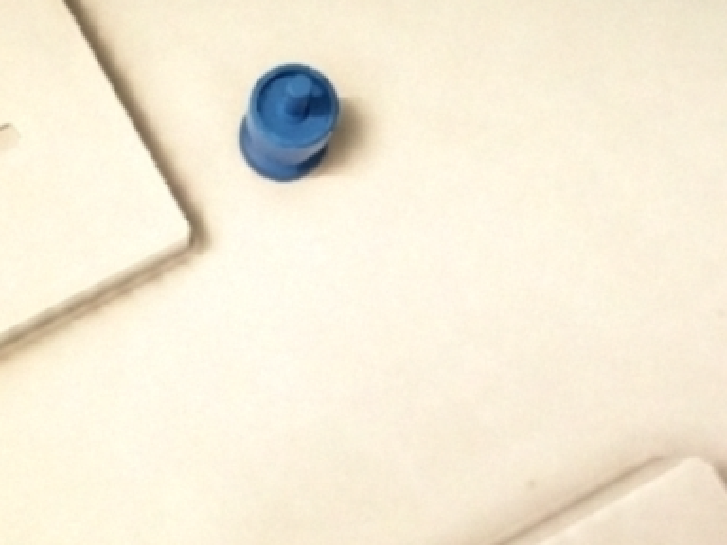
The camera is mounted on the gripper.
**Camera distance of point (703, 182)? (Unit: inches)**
approximately 7.0 in

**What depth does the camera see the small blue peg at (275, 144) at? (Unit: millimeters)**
approximately 149 mm

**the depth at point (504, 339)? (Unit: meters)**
approximately 0.165 m

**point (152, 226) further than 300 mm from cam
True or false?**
false

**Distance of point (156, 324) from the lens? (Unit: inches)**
approximately 6.1 in

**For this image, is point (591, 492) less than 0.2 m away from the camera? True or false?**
true

